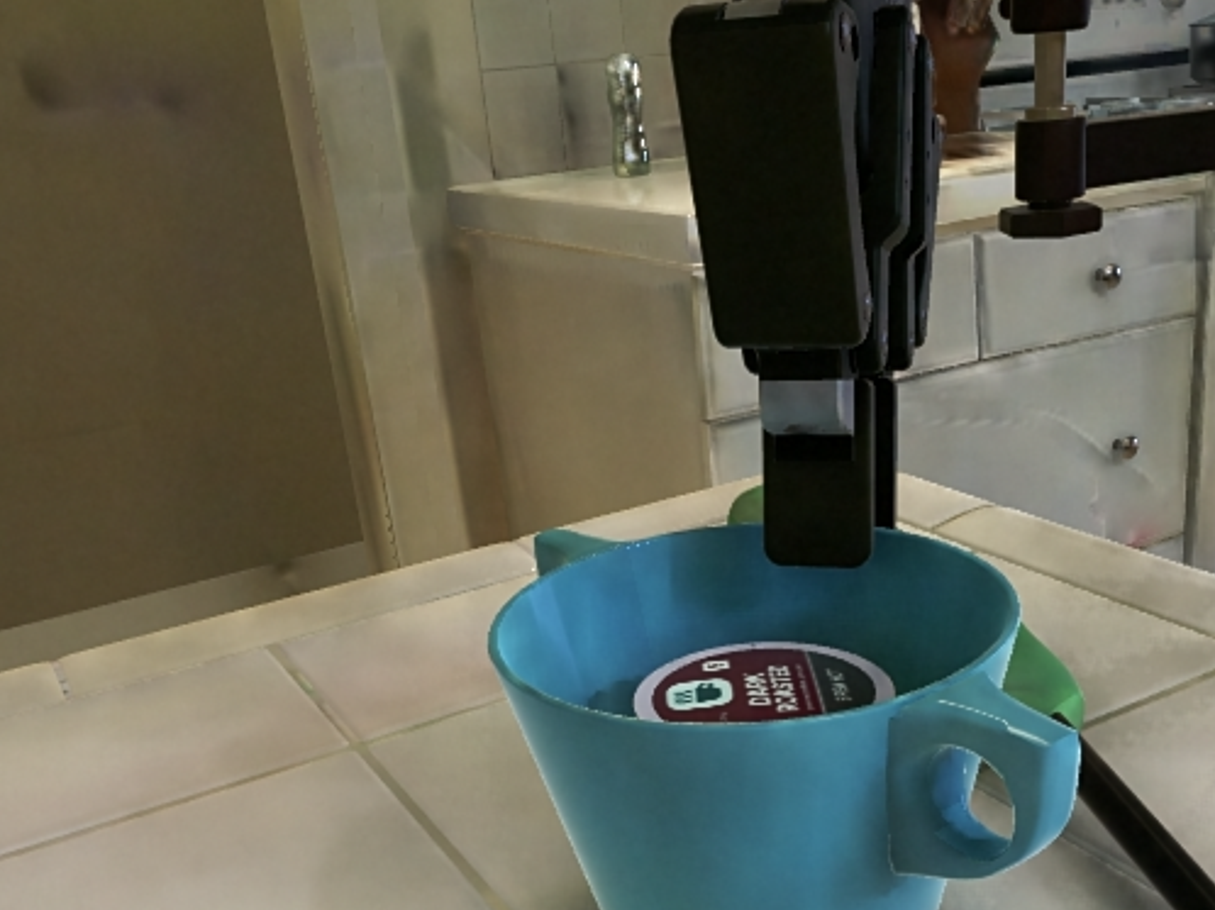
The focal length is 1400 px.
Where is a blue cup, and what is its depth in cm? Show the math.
Location: (823, 906)
Edges: (561, 821), (1019, 620)
Size in pixels = sqrt((1019 - 561)^2 + (821 - 620)^2) = 500 px
True size ≈ 8.8 cm
Depth = focal length * true size / size in pixels = 1400 * 8.8 / 500 = 24.6 cm
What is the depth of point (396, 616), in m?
0.454
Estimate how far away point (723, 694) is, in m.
0.263
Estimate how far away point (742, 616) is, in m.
0.307
